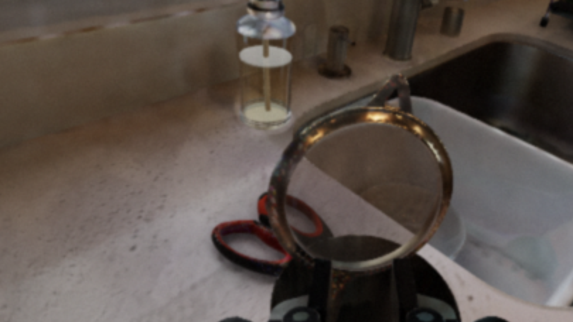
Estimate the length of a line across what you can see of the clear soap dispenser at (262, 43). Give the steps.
Real span ≈ 6.7 cm
Opposite edges: (234, 39), (295, 49)
Span in pixels = √((295 - 234)² + (49 - 39)²) = 62 px
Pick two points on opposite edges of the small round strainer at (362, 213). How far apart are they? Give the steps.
Real span ≈ 7.7 cm
Opposite edges: (291, 255), (451, 162)
Span in pixels = √((451 - 291)² + (255 - 162)²) = 185 px
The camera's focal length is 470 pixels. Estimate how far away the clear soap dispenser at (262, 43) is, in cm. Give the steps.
Distance from the camera = focal length · real span / span in pixels = 470 · 6.7 / 62 = 50.8 cm
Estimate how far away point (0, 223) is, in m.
0.401
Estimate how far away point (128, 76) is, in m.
0.552
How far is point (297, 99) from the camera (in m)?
0.645
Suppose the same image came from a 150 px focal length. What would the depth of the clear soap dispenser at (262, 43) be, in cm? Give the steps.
Distance from the camera = focal length · real span / span in pixels = 150 · 6.7 / 62 = 16.2 cm
